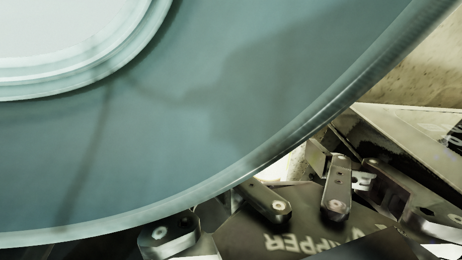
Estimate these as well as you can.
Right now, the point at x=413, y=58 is 17.1 cm from the gripper tips.
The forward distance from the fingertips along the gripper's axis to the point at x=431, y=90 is 3.5 cm.
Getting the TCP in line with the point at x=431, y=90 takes 19.8 cm to the right and 5.0 cm up.
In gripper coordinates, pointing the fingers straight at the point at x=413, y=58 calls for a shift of 14.8 cm to the right and 8.3 cm up.
